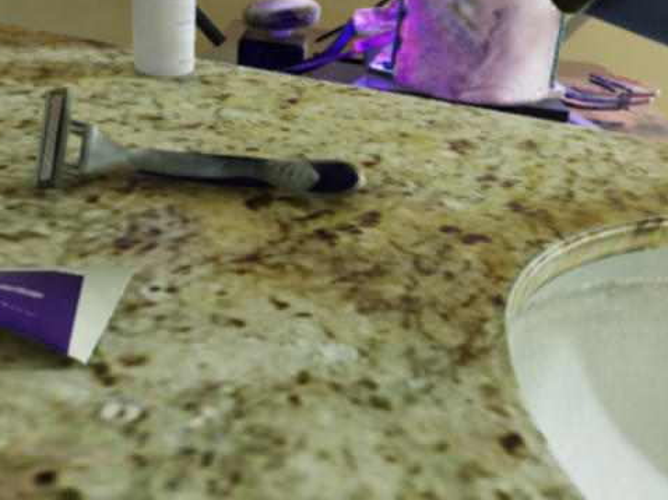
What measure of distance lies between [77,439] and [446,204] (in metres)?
0.202

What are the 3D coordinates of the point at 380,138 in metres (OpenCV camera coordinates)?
(0.025, -0.058, 0.414)

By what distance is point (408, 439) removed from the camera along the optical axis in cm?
19.5

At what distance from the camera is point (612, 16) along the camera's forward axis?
175mm

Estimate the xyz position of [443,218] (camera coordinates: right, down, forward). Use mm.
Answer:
(46, -13, 326)

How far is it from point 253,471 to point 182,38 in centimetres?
34.4

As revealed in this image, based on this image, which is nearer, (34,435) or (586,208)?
(34,435)

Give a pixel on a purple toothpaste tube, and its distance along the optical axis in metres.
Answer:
[60, 305], 0.221 metres

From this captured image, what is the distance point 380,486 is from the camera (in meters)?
0.179

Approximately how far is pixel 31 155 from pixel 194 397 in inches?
7.16

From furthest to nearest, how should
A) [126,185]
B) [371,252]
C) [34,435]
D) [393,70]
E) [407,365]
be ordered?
[393,70] > [126,185] > [371,252] > [407,365] > [34,435]

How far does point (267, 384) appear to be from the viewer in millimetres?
209

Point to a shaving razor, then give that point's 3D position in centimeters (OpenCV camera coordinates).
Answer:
(266, 176), at (-2.7, -3.0, 32.2)

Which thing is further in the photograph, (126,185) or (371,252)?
(126,185)

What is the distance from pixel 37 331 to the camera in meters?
0.206

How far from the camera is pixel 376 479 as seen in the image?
0.593 ft

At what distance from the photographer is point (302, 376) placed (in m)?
0.215

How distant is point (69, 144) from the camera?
355 mm

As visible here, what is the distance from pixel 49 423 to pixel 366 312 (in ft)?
0.336
